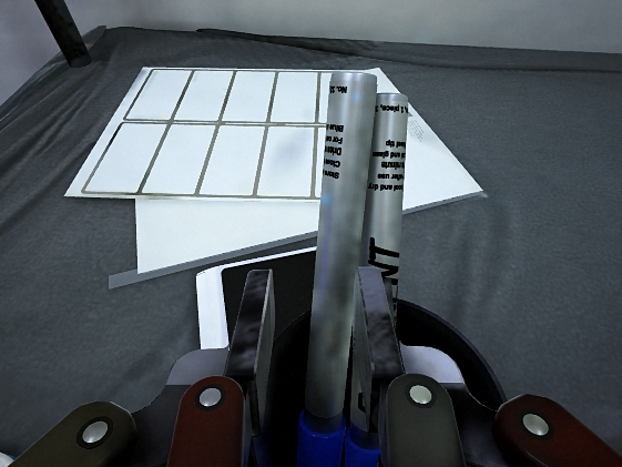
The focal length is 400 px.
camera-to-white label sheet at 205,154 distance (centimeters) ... 38.2
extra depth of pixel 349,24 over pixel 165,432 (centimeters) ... 44.4
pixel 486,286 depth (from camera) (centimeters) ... 29.4
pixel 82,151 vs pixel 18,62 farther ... pixel 18,62
